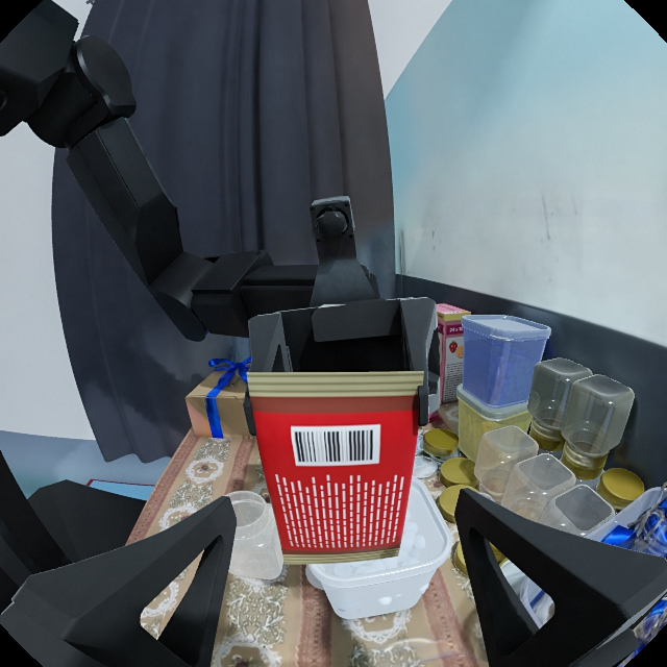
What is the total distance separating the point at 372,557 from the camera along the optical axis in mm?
135

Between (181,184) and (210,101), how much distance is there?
0.289m

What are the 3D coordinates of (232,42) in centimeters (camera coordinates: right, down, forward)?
(-33.1, -95.8, 63.5)

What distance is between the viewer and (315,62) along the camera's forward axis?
0.717m

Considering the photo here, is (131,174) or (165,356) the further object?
(165,356)

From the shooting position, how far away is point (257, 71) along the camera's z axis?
0.733 m

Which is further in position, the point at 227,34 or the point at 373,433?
the point at 227,34

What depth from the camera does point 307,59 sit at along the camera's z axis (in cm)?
71.9

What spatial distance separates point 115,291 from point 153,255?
671 mm

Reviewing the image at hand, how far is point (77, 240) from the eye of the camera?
0.768 meters

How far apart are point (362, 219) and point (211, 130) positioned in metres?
0.542

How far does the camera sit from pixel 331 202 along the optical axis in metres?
0.177

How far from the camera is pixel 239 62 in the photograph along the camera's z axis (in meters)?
0.674

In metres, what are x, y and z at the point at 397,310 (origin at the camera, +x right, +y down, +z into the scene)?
(0.037, -0.013, 0.172)

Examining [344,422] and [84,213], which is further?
[84,213]

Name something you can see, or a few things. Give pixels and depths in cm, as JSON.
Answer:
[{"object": "jar", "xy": [584, 428], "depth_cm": 22.1}, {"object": "red snack packet", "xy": [332, 486], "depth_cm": 11.5}]

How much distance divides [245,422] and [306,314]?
0.365m

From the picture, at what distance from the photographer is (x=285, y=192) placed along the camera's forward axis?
2.606ft
